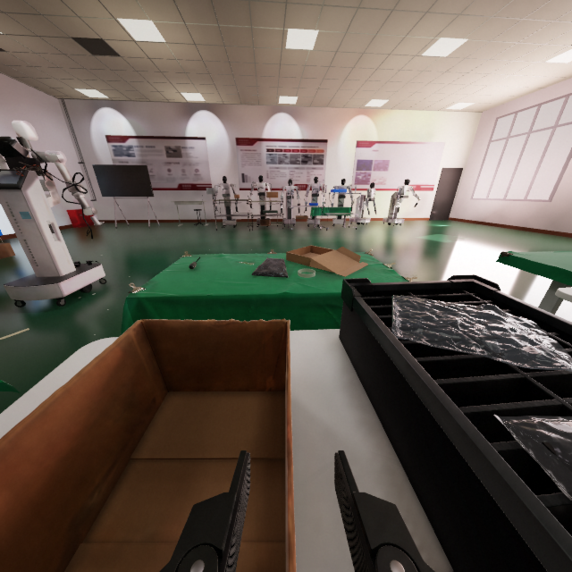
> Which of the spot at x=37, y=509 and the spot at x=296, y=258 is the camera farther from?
The spot at x=296, y=258
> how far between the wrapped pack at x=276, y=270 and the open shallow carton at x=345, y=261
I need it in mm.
398 millimeters
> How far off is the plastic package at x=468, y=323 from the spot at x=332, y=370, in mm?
252 millimeters
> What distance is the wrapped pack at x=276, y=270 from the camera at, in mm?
1072 millimeters
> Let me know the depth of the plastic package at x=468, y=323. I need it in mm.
341 millimeters
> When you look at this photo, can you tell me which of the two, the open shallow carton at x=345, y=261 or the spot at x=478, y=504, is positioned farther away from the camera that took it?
The open shallow carton at x=345, y=261
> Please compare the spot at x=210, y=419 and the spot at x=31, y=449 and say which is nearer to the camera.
The spot at x=31, y=449
